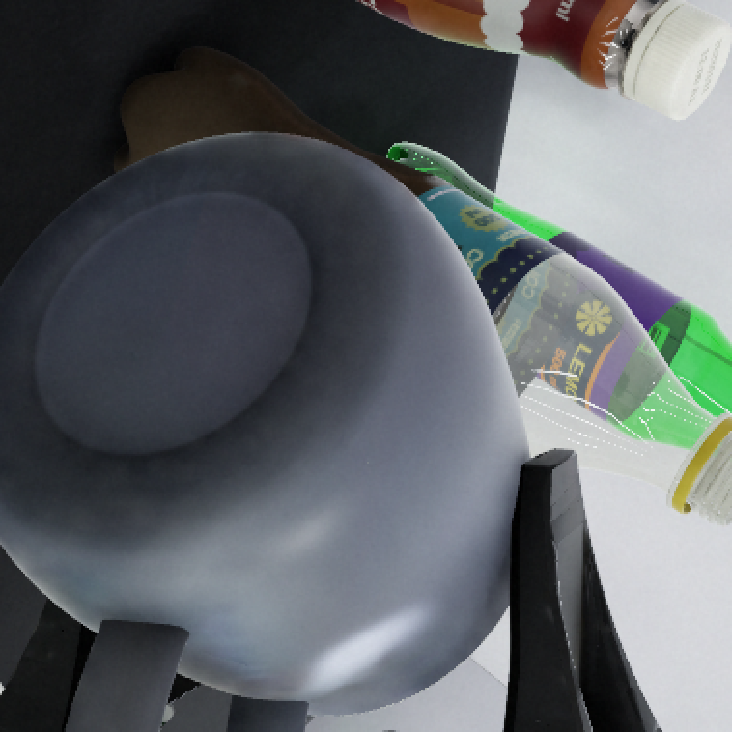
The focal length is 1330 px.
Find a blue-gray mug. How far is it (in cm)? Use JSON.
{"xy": [211, 389], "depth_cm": 20.4}
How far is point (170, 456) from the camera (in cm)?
19.7
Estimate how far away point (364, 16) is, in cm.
54.7
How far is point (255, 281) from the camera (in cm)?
21.3
